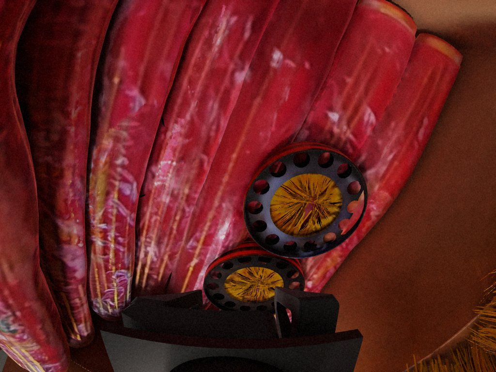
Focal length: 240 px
* **Aim at the black holed ring seen at [251, 195] image vertical direction:** up
* **wrist-cam fingertip alignment to the surface at [290, 128]:** right: 5.6 centimetres, then up: 14.8 centimetres
* **the black holed ring seen at [251, 195] forward separation from the jaw tips along the gripper's pointing direction:** 12.6 centimetres
